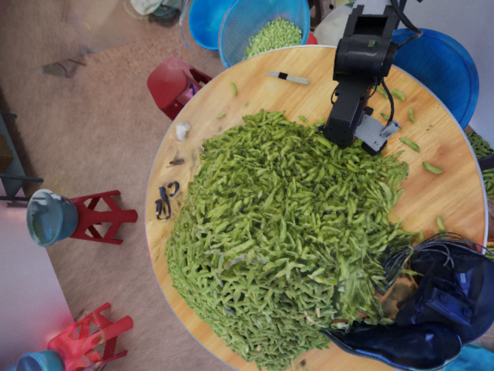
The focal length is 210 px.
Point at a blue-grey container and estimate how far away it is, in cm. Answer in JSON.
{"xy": [59, 228], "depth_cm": 146.8}
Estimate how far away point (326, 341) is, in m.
0.656
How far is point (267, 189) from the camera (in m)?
0.533
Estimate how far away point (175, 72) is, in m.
1.216
